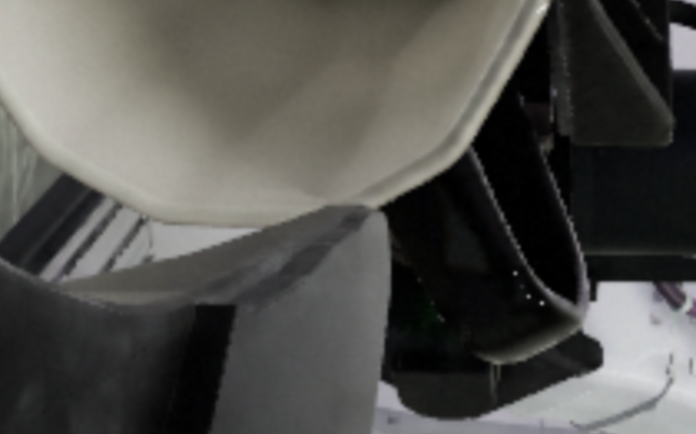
* **pixel (x=44, y=230) observed depth:** 788 millimeters.
* **greater camera distance (pixel (x=379, y=4), pixel (x=263, y=180)):** Pixel (x=379, y=4).
* **pixel (x=4, y=8) camera depth:** 190 millimeters.
